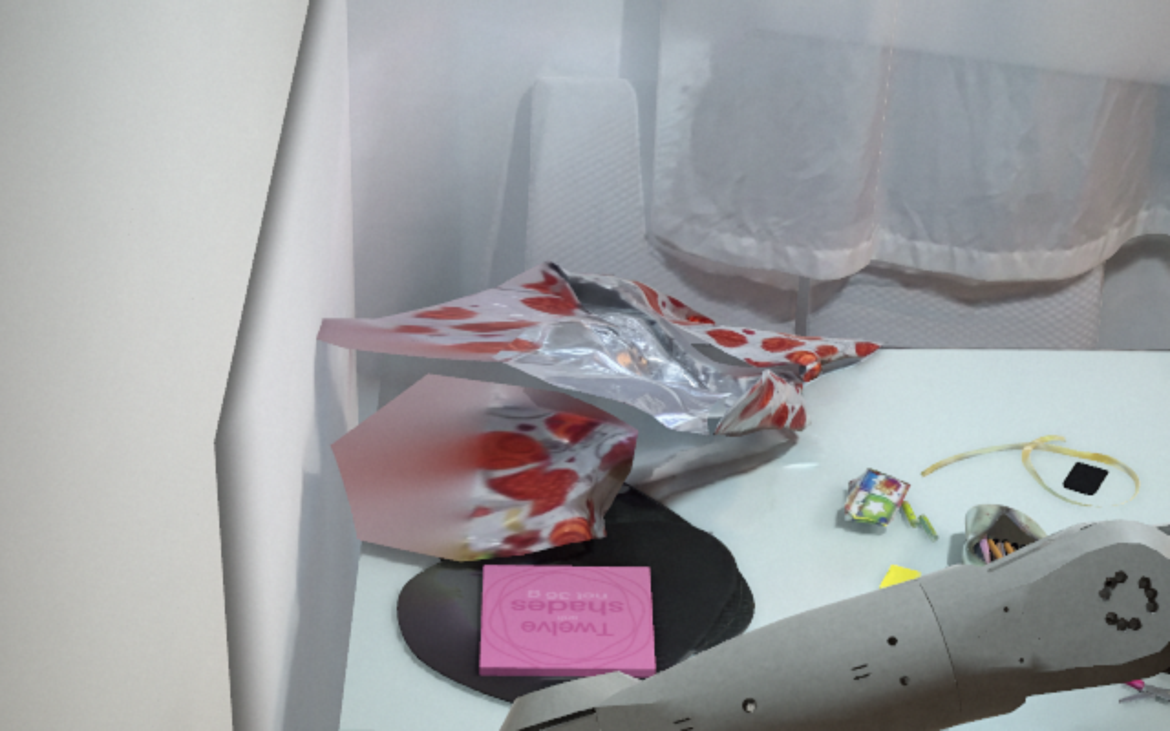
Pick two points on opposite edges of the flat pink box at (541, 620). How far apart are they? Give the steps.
Real size ≈ 19.0 cm
Opposite edges: (480, 620), (652, 622)
Size in pixels = √((652 − 480)² + (622 − 620)²) = 172 px
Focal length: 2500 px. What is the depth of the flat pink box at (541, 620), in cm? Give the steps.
Distance = focal length × real size ÷ size in pixels = 2500 × 19.0 ÷ 172 = 276.2 cm
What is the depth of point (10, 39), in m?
1.330
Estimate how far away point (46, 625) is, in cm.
145.8
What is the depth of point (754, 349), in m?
3.196
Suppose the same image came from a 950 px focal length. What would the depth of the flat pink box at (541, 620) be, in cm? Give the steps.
Distance = focal length × real size ÷ size in pixels = 950 × 19.0 ÷ 172 = 104.9 cm
